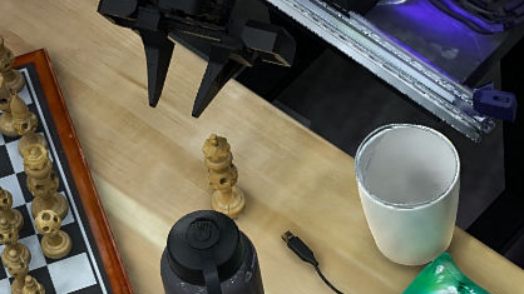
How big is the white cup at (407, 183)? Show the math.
True span ≈ 14.0 cm
Opposite edges: (407, 124), (407, 264)
Span in pixels = 264 − 124 = 140 px
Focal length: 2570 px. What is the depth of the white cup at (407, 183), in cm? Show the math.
Distance from the camera = focal length × true span ÷ span in pixels = 2570 × 14.0 ÷ 140 = 257.0 cm
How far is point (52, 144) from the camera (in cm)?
259.4
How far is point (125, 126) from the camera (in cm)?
262.6
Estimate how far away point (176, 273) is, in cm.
230.1
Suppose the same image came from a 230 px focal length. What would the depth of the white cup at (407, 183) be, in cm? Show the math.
Distance from the camera = focal length × true span ÷ span in pixels = 230 × 14.0 ÷ 140 = 23.0 cm
